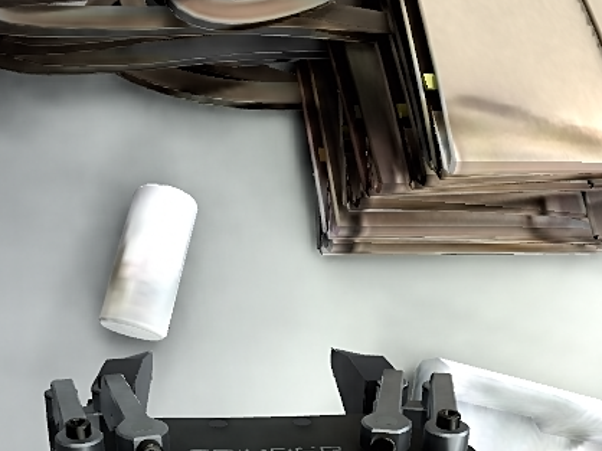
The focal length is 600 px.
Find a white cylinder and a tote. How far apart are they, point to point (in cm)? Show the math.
White cylinder: pixel (157, 229), depth ≈ 30.1 cm
Tote: pixel (496, 55), depth ≈ 27.7 cm
Offset across the image ≈ 19.9 cm
Depth offset = 30.1 - 27.7 = 2.4 cm
Distance = sqrt(offset across the image^2 + depth offset^2) = sqrt(19.9^2 + 2.4^2) = 20.0 cm
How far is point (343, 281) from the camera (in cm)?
34.8
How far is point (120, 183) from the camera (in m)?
0.343
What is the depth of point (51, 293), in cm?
32.1
